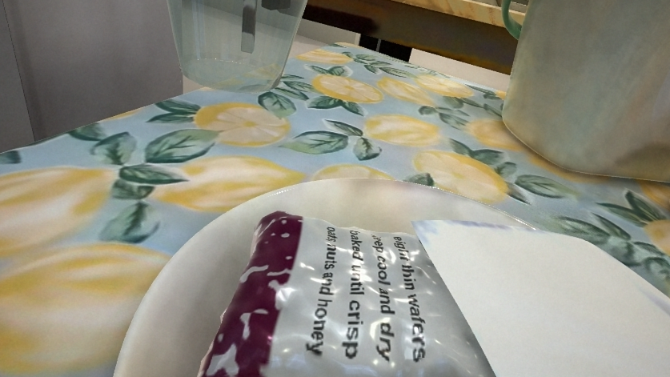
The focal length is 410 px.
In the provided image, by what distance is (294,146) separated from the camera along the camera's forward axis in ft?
1.035

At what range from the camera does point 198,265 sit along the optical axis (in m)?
0.166

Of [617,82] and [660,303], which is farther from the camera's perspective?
[617,82]

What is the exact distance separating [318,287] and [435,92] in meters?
0.420

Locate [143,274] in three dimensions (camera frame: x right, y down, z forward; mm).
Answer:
(-85, 38, 189)

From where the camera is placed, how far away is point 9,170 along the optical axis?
0.235 metres

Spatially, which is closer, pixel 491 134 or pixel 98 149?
pixel 98 149

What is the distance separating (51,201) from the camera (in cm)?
21.9

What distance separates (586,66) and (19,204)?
0.402 meters

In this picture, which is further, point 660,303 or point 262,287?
point 660,303

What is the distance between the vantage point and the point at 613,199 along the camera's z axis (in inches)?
13.31

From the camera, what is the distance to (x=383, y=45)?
38.91 inches

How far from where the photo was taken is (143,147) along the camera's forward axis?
278 millimetres

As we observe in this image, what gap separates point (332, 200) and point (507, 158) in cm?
22.2

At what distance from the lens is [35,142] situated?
0.263m

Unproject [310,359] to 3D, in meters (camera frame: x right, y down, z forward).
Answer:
(-0.007, 0.047, 0.112)

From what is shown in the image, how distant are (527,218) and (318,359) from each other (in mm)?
228
